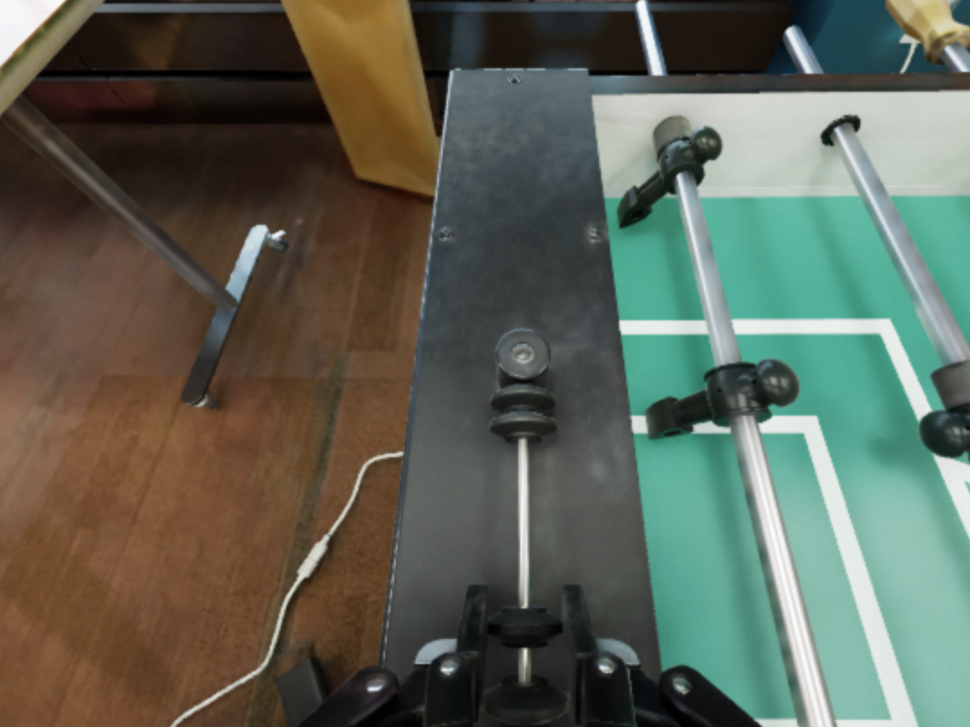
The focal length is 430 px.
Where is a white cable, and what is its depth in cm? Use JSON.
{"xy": [306, 567], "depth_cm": 93.9}
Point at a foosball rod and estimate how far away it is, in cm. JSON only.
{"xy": [726, 396], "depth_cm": 25.5}
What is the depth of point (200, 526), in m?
1.000
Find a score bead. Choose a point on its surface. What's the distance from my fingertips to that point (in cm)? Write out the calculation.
Where the fingertips would meet: pixel (524, 606), depth: about 16.1 cm
Score bead: pixel (501, 625), depth: about 15.2 cm
Ahead = object depth - fingertip depth = 15.2 - 16.1 = -0.9 cm
Right of the fingertips: about -0.8 cm
Down from the fingertips: about 0.1 cm
Straight-line distance = sqrt(ahead^2 + right^2 + down^2) = sqrt((-0.9)^2 + (-0.8)^2 + 0.1^2) = 1.2 cm
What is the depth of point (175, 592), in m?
0.938
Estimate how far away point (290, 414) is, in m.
1.122
